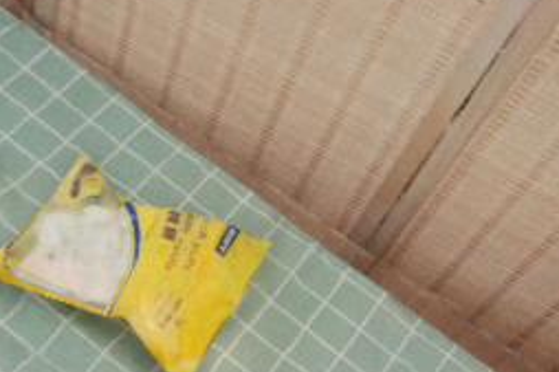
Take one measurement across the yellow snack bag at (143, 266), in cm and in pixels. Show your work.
Physical size ≈ 21.6 cm
Edge pixels: (39, 211), (232, 314)
Size in pixels = √((232 − 39)² + (314 − 211)²) = 219 px
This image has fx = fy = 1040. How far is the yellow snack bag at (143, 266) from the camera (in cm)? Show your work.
Distance = focal length × physical size / size in pixels = 1040 × 21.6 / 219 = 102.6 cm
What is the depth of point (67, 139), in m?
1.134
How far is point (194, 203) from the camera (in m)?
1.138
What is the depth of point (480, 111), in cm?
106.8
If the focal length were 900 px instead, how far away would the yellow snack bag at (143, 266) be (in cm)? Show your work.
Distance = focal length × physical size / size in pixels = 900 × 21.6 / 219 = 88.8 cm
